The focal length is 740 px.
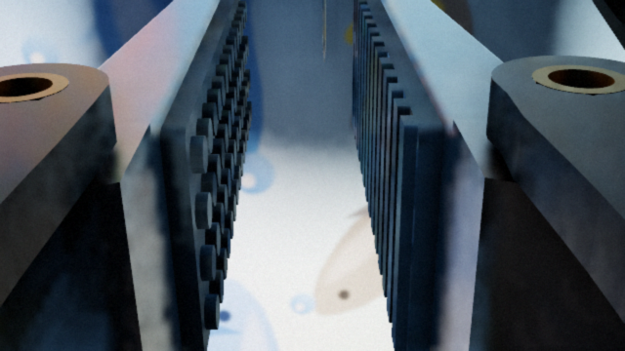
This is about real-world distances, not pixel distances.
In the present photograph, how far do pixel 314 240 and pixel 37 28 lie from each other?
0.251ft

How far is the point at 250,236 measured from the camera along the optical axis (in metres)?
0.175

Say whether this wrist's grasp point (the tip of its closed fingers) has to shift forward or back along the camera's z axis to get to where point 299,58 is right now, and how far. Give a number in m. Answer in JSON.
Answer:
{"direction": "forward", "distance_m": 0.043}

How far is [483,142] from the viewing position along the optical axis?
0.163 ft

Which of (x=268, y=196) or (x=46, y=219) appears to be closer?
(x=46, y=219)

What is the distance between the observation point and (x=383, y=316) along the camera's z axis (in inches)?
7.28

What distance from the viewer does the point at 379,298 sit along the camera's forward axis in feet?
0.599

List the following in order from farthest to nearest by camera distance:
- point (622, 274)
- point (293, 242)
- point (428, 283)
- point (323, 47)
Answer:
1. point (293, 242)
2. point (323, 47)
3. point (428, 283)
4. point (622, 274)

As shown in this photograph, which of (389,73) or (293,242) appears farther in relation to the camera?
(293,242)

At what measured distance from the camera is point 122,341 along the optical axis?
0.049m

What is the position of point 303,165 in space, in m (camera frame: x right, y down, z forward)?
(-0.002, -0.002, 0.167)

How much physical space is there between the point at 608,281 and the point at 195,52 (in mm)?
55

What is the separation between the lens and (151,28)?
84 millimetres

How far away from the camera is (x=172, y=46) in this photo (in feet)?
0.251

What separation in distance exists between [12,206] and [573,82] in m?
0.035

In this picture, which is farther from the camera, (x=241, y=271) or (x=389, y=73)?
(x=241, y=271)

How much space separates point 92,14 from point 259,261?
0.068 m

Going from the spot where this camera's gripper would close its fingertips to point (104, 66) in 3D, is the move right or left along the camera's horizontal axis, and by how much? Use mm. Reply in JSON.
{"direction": "left", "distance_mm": 18}

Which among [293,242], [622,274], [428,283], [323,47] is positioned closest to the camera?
[622,274]

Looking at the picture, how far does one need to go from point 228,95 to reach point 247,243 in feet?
0.300

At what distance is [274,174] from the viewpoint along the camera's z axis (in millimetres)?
168

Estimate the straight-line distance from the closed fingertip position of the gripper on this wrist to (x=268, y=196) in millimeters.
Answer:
62

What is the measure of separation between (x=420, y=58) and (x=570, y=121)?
33 millimetres

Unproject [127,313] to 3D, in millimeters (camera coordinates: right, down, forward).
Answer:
(-12, 9, 48)

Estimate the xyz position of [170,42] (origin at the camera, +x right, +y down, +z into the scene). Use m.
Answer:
(-0.015, -0.014, 0.078)

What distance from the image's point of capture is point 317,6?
15.2 centimetres

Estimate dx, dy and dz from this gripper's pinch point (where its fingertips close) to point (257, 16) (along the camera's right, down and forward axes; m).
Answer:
(-0.010, -0.015, 0.039)
